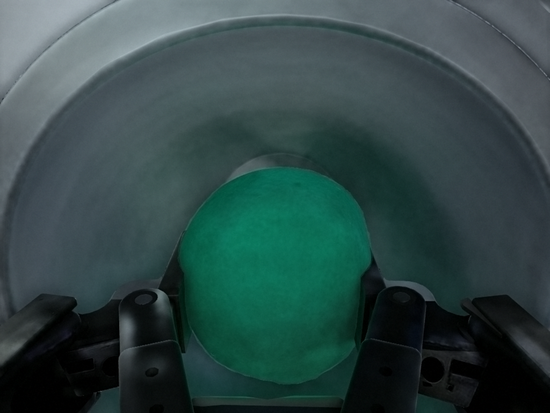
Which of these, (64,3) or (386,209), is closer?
(64,3)

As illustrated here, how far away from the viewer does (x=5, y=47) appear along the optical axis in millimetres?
97

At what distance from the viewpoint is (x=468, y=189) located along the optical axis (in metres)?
0.142

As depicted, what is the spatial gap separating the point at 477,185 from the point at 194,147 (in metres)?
0.093

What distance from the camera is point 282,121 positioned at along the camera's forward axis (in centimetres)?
16.0

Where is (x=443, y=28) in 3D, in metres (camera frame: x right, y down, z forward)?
(0.034, -0.036, 0.092)

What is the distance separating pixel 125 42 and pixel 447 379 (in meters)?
0.104

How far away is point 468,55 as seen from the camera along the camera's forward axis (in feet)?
0.309

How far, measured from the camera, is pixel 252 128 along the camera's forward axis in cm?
16.2

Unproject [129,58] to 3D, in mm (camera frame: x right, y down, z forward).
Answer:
(-30, -31, 95)

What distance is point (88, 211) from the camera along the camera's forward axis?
0.145 meters

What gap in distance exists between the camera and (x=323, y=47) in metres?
0.119

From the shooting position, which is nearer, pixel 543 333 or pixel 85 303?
pixel 543 333

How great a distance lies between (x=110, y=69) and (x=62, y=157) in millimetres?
36

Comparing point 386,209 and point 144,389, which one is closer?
point 144,389

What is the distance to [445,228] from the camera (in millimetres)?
157
